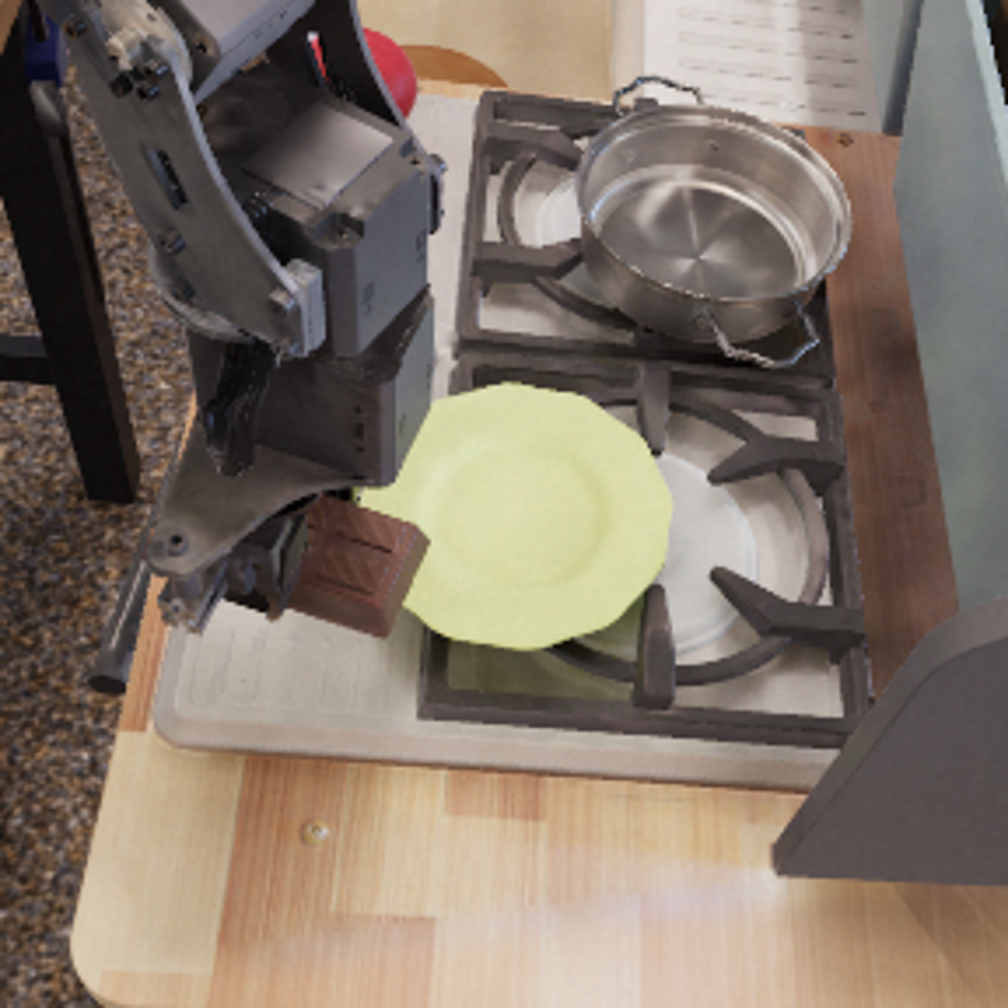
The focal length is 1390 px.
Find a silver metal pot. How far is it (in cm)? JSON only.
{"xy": [722, 190], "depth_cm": 53.1}
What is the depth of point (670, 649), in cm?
41.4
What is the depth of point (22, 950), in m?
0.873
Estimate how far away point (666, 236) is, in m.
0.512
